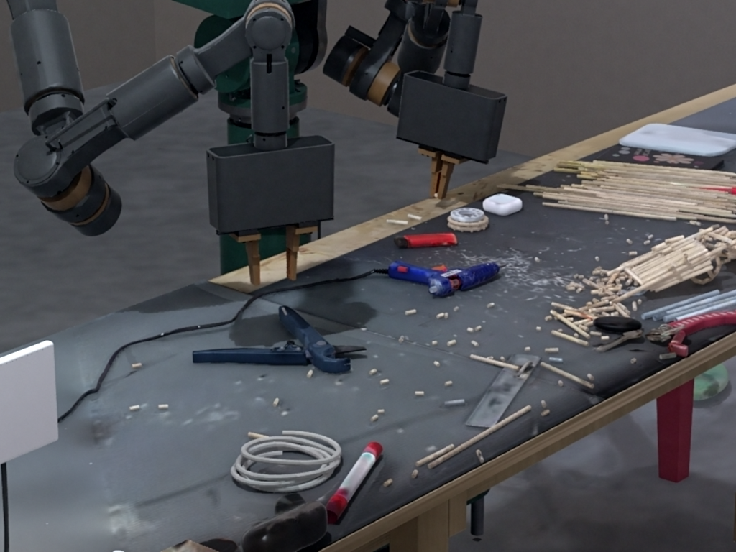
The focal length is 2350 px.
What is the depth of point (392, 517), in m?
2.306
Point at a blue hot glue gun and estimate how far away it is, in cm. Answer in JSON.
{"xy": [440, 284], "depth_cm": 288.6}
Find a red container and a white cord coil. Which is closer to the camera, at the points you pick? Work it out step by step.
Red container: at (415, 239), depth ≈ 307.5 cm
White cord coil: at (276, 443), depth ≈ 243.6 cm
Depths: 243.6 < 307.5
Closer to the camera: white cord coil
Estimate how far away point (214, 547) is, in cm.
220.9
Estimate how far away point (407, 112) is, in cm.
320.7
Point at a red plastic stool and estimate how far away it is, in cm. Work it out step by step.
Location: (671, 470)
Opposite edges: (656, 428), (691, 430)
Size in pixels = √((691 − 656)² + (430 − 428)²) = 35 px
Physical size ≈ 6.0 cm
Distance from the camera = focal length × physical size / size in pixels = 2350 × 6.0 / 35 = 402.9 cm
